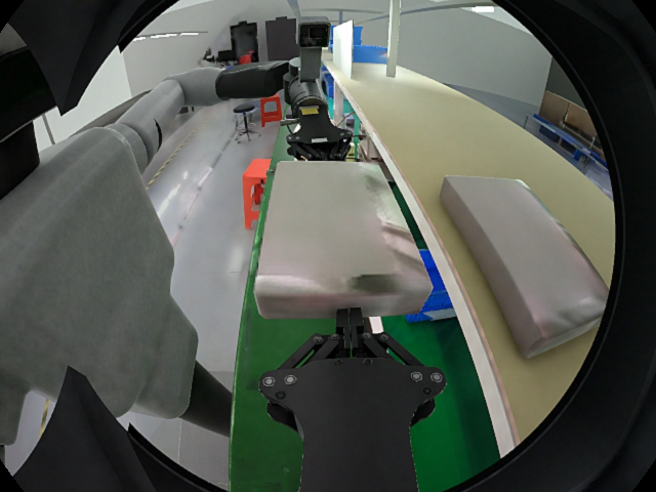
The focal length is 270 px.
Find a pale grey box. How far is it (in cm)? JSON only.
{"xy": [322, 221], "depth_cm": 21.5}
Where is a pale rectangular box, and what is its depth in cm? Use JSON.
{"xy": [526, 261], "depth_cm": 17.2}
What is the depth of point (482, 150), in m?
0.404
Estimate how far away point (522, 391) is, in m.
0.127
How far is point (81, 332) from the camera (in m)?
0.138
